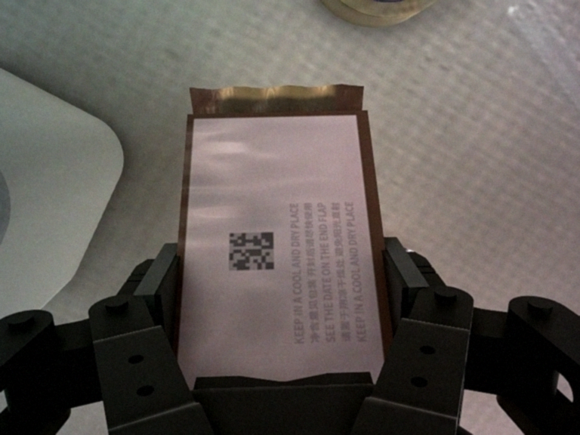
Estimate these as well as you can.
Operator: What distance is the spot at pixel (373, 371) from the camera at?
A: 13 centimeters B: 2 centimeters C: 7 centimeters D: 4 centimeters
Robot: A: 13 centimeters
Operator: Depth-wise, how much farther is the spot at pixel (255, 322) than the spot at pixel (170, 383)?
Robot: 5 centimeters
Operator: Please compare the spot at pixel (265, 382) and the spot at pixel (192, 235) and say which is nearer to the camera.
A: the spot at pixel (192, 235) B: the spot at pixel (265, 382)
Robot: B: the spot at pixel (265, 382)
